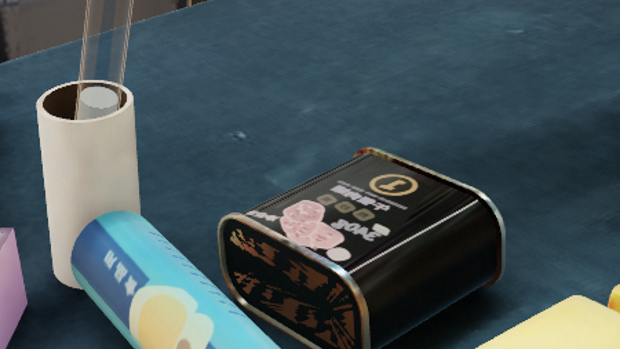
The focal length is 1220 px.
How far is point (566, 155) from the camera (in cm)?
68.9
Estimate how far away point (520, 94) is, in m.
0.767
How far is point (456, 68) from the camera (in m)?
0.814
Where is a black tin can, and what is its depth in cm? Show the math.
Pixel: (440, 235)
Edges: (252, 311), (486, 194)
Span in the image = √((486 - 252)² + (311 - 194)²) = 262 px
Actual span ≈ 12.2 cm
Distance = focal length · actual span / span in the image = 1220 · 12.2 / 262 = 56.8 cm
